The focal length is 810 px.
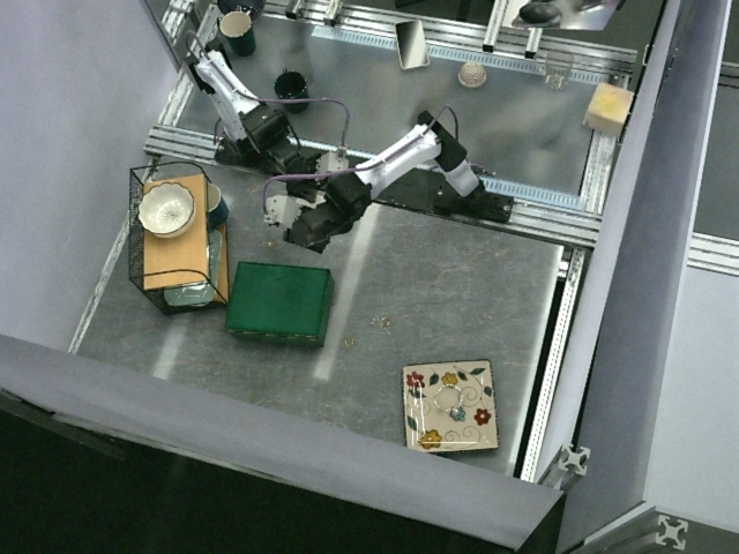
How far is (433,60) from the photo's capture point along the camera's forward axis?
2.24 metres

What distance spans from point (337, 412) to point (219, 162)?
0.77 meters

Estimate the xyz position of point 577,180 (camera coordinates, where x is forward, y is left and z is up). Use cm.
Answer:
(205.2, -52.9, 24.5)

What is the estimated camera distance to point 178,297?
6.663ft

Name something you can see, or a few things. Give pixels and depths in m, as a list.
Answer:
- floral tray [426, 432]: 1.851 m
- storage rack [173, 264]: 1.911 m
- phone [410, 58]: 2.240 m
- green jewelry box [285, 293]: 1.935 m
- computer mouse [530, 12]: 1.819 m
- white scalloped dish [178, 214]: 1.954 m

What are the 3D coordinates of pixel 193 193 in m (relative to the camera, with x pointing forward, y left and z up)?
(1.979, 0.431, 0.205)

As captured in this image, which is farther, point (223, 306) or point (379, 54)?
point (379, 54)

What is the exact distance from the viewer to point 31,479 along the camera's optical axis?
8.912 feet

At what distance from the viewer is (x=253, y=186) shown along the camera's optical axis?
7.089 ft

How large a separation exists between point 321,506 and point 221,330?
847 millimetres

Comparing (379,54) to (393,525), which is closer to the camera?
(379,54)

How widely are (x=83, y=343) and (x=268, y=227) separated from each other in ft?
1.80

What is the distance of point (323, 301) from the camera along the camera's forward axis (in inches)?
75.53

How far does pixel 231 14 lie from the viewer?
2249 mm

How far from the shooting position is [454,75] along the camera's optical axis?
2216 millimetres

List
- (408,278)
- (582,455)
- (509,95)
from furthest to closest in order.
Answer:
(509,95) > (408,278) > (582,455)

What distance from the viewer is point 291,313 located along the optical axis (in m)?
1.91

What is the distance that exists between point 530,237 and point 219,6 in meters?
1.10
